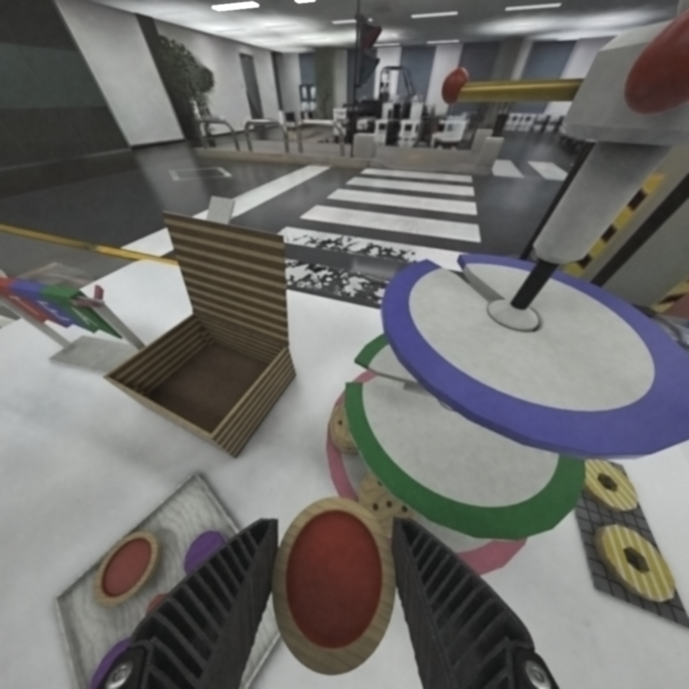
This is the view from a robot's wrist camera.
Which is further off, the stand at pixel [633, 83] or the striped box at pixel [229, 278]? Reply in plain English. The striped box is the more distant one.
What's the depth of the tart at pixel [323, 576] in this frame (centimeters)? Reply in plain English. The depth is 9.6cm.
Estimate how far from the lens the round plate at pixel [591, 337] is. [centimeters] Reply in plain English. Close to 10.8cm.
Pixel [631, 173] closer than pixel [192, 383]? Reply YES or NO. YES
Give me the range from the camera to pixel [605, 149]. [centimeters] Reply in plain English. Estimated at 7.0cm.
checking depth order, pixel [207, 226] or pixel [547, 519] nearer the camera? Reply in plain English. Pixel [547, 519] is nearer.
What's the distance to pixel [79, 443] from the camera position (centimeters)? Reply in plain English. 31.6cm from the camera.
